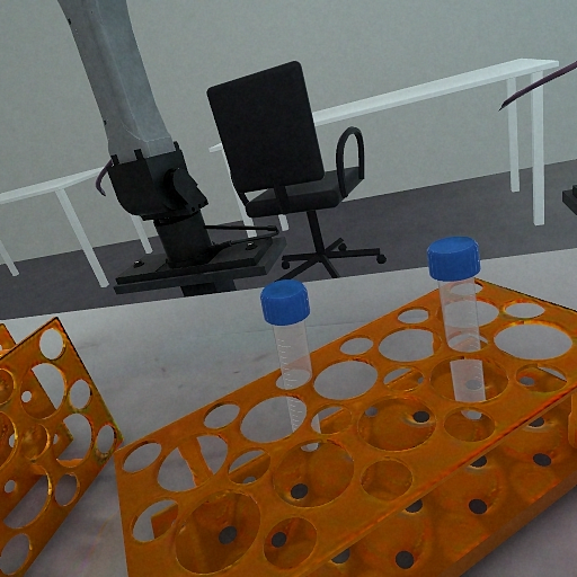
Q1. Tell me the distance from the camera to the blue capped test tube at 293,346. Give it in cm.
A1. 19.7

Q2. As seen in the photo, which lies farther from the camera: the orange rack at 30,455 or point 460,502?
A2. orange rack at 30,455

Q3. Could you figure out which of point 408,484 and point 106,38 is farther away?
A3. point 106,38

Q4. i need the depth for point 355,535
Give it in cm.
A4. 13.4

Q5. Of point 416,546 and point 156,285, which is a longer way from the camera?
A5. point 156,285

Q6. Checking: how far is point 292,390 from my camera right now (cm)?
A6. 20.6

